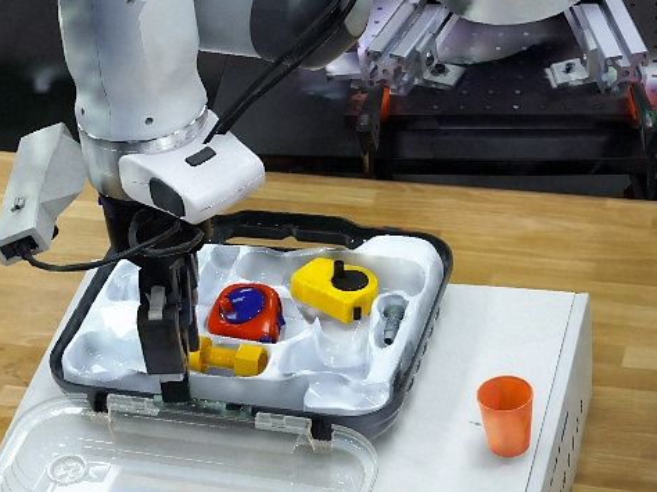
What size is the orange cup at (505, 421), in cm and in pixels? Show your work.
True size ≈ 6.0 cm
Endpoints: (505, 375), (505, 457)
Apparent size = 457 − 375 = 82 px
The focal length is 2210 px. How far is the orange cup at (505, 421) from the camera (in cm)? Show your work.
Depth = focal length × true size / apparent size = 2210 × 6.0 / 82 = 161.7 cm
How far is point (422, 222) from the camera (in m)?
2.043
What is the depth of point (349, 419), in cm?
162.8
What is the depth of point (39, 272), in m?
2.082
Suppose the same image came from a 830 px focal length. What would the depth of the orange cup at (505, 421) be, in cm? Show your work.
Depth = focal length × true size / apparent size = 830 × 6.0 / 82 = 60.7 cm
